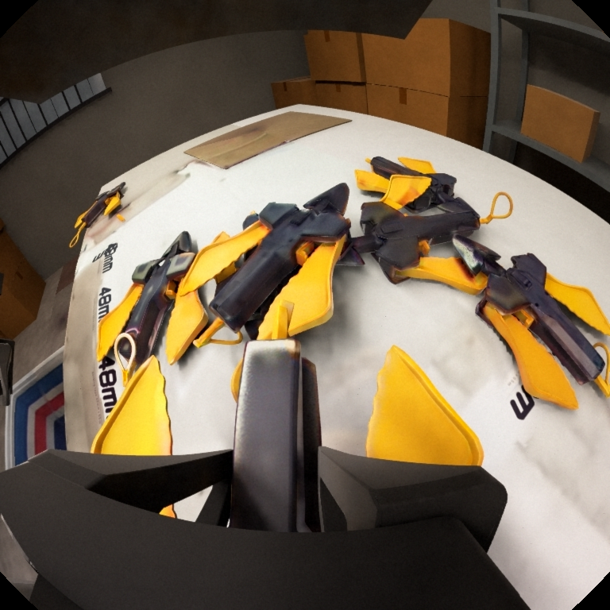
The toy near [279, 237] has a depth from the camera of 25 cm.
Pixel [502, 519] is at a depth of 13 cm.
A string stretched from the toy near [279, 237] to the cardboard sheet near [271, 131] would measure 67 cm.
Along the camera's viewing axis, the cardboard sheet near [271, 131] is 73 cm out.
The camera sees pixel [496, 403] at a depth of 19 cm.
Pixel [206, 358] is at a depth of 26 cm.
Of pixel [178, 350] and pixel [285, 500], the camera is farther from pixel [178, 350].
